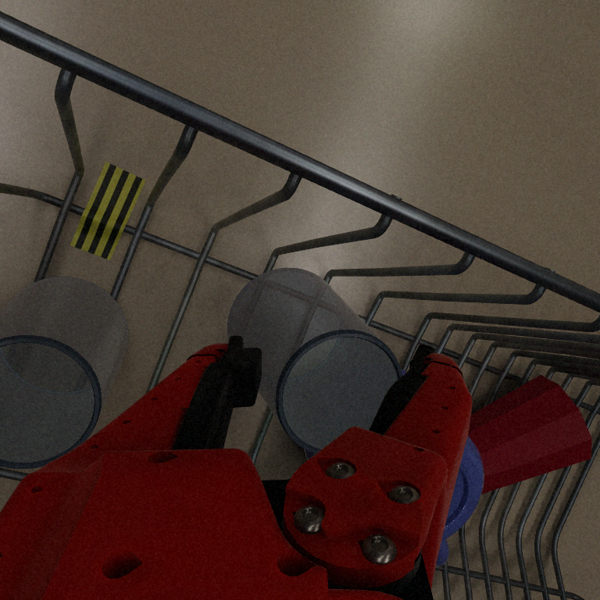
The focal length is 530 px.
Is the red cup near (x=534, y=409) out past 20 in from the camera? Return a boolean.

false

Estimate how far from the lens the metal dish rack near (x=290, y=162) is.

I'd estimate 4.7 in.

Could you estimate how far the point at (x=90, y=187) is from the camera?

Approximately 7.7 in.

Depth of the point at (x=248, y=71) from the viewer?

About 8.0 in from the camera.

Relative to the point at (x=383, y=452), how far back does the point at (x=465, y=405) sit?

Depth difference is 1.4 in.

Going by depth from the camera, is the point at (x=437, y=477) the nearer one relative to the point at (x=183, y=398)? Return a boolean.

true

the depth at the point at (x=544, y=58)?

I'd say 9.4 in.

